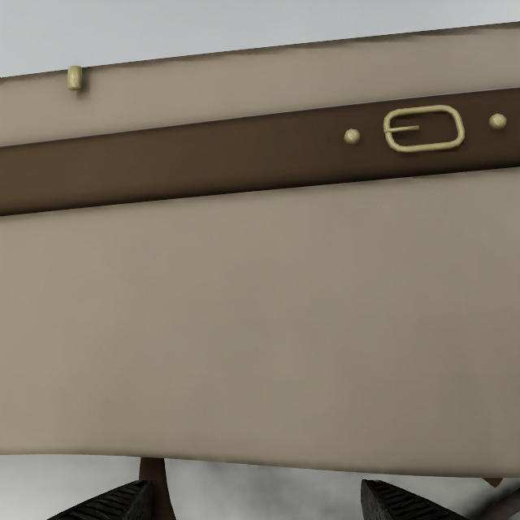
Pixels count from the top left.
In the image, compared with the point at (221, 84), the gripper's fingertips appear lower.
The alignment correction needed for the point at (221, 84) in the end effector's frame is 14 mm to the left and 137 mm up.
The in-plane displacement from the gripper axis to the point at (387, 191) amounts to 45 mm to the right and 97 mm up.
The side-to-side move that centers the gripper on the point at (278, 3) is 8 mm to the right.
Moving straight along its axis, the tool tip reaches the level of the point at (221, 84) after 43 mm.
